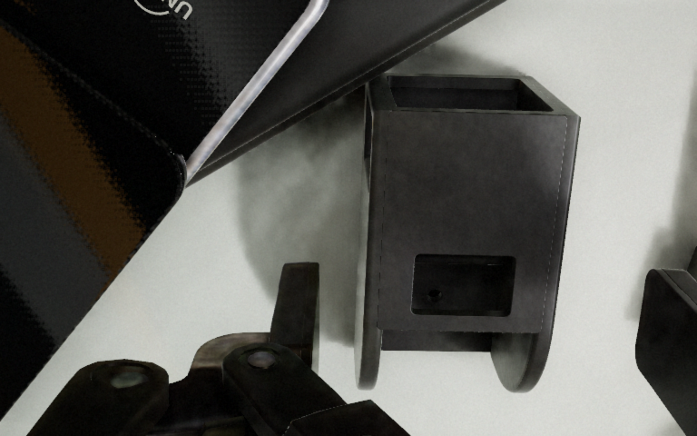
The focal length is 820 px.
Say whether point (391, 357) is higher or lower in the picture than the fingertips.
lower
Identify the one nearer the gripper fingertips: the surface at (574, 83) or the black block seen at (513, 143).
black block seen at (513, 143)
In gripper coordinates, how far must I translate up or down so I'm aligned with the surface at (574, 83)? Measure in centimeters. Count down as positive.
-3.4
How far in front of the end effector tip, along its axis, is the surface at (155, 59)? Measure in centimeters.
2.2
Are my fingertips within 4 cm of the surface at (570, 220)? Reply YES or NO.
NO
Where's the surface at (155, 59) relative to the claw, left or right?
left
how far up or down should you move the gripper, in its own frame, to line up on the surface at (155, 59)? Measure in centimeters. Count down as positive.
-4.6
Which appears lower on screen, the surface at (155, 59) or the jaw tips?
the jaw tips
